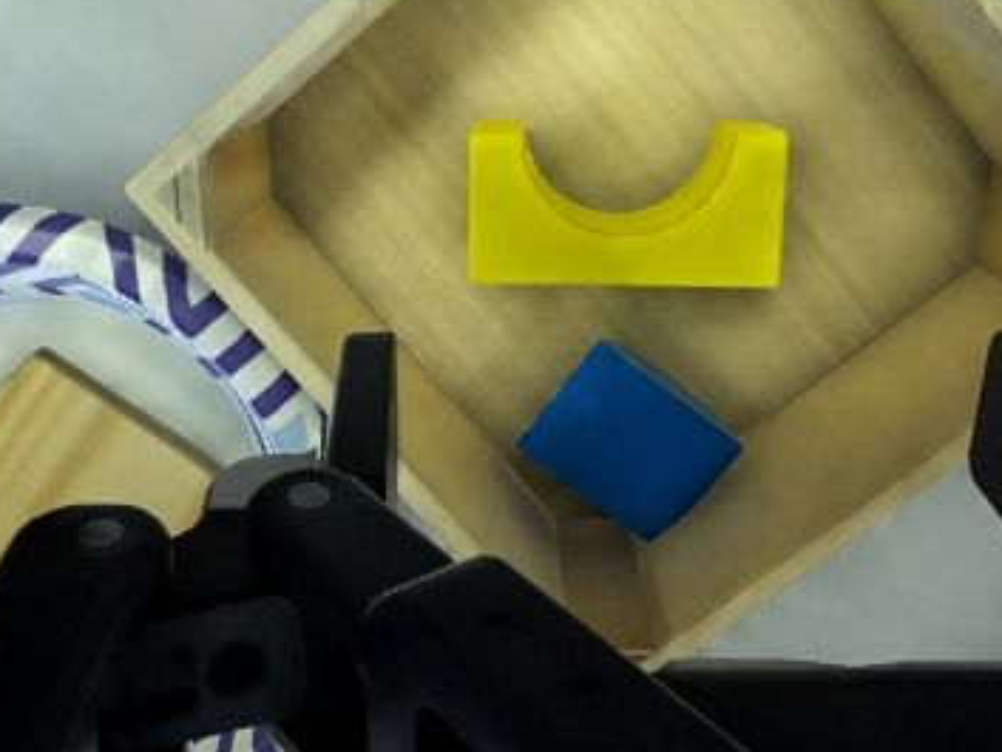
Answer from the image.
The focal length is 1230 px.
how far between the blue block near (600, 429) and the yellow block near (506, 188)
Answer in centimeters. About 6 centimeters, straight-line.
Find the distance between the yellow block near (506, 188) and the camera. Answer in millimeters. Close to 236 millimeters.
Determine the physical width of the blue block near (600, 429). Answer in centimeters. I'd estimate 4 centimeters.
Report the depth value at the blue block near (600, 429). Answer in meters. The depth is 0.26 meters.
